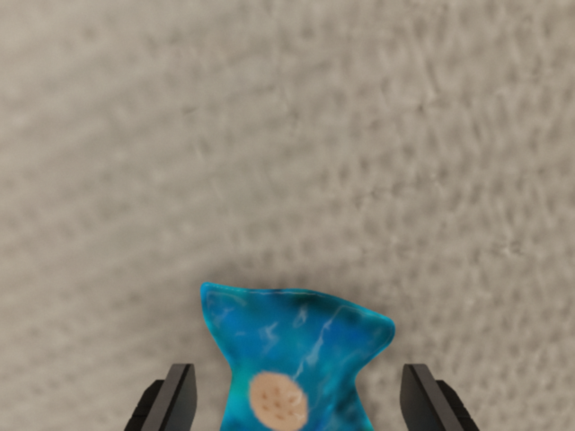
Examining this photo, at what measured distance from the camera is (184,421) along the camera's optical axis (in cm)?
11.0

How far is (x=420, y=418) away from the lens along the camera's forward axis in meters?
0.105

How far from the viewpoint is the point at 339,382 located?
117 mm

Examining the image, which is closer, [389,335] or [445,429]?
[445,429]

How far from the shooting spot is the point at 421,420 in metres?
0.104

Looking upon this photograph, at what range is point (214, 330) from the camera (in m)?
0.117

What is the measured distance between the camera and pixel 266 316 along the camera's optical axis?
4.43 inches

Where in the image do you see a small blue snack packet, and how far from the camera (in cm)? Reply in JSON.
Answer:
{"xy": [293, 382], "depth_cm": 11.1}

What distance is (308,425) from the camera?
0.115m

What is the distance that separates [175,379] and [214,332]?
0.062ft

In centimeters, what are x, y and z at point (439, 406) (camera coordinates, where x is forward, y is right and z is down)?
(9.9, 4.6, 5.8)

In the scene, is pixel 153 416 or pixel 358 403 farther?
pixel 358 403

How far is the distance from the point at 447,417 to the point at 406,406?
2.4cm

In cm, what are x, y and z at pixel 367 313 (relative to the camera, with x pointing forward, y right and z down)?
(11.6, 2.8, 3.5)

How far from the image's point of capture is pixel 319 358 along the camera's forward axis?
112 millimetres
